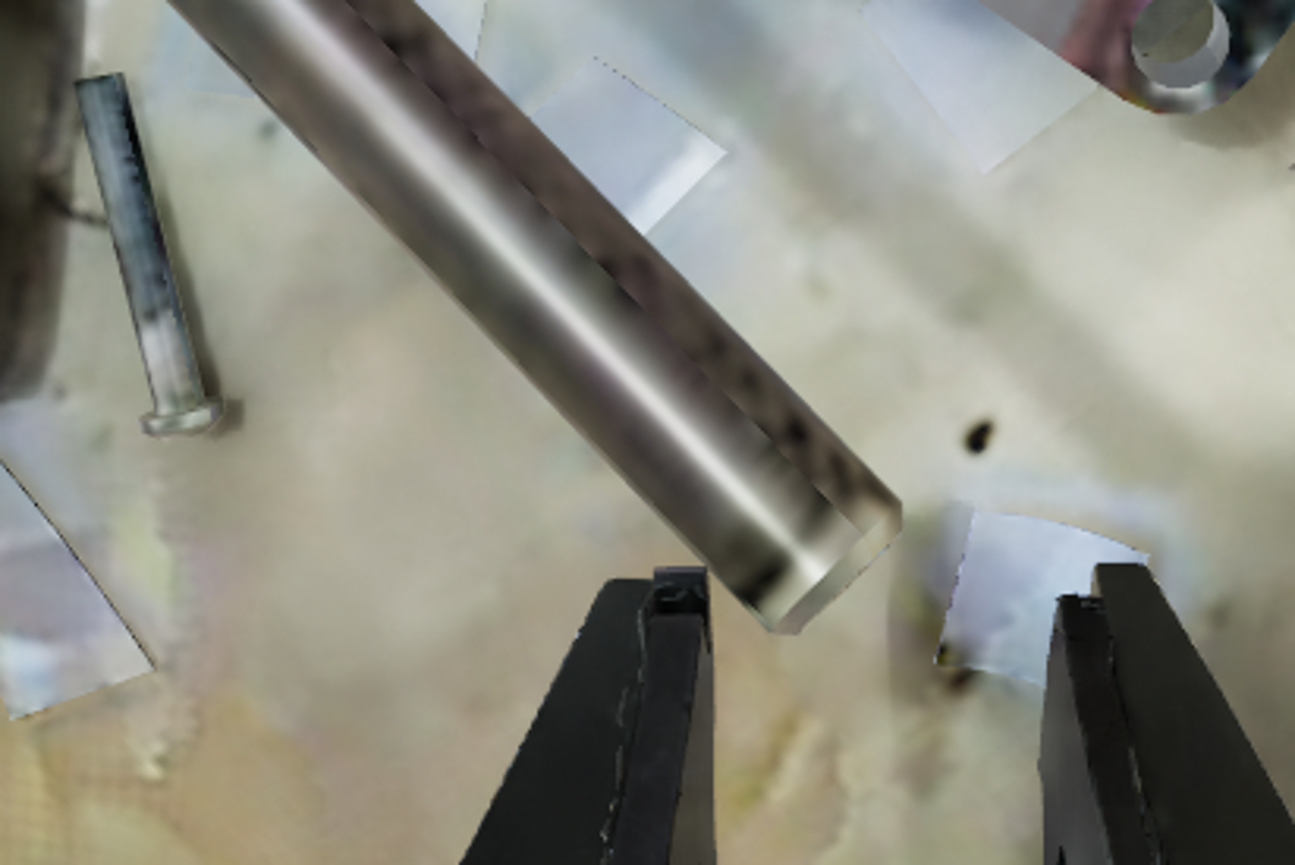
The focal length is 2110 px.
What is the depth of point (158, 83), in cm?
16.0
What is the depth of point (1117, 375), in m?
0.16
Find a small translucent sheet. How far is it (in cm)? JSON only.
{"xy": [20, 614], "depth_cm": 17.1}
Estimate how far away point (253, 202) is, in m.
0.16
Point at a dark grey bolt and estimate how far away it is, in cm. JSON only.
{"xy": [168, 413], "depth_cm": 16.1}
